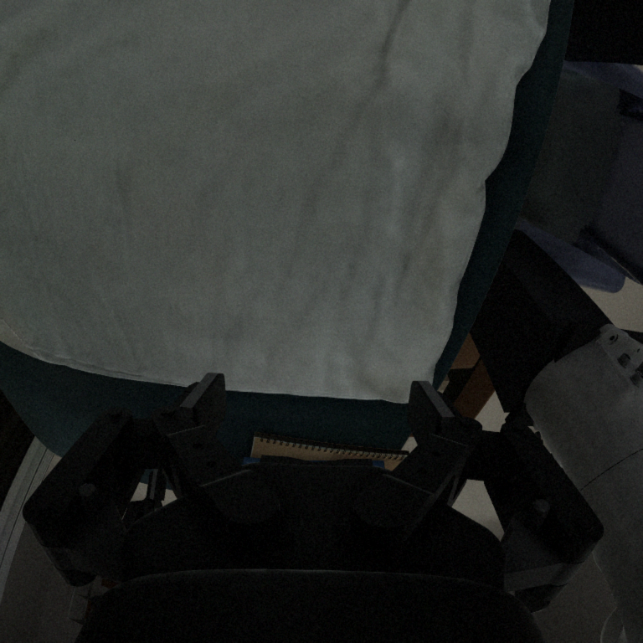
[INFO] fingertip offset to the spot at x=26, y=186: 265mm to the left, 141mm up, 80mm forward
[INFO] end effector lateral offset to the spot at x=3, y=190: 305mm to the left
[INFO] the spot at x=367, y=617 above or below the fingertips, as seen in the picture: below
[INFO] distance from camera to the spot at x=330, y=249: 245mm
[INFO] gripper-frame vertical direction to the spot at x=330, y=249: up
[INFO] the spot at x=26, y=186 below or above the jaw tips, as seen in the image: above
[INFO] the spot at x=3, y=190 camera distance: 197mm
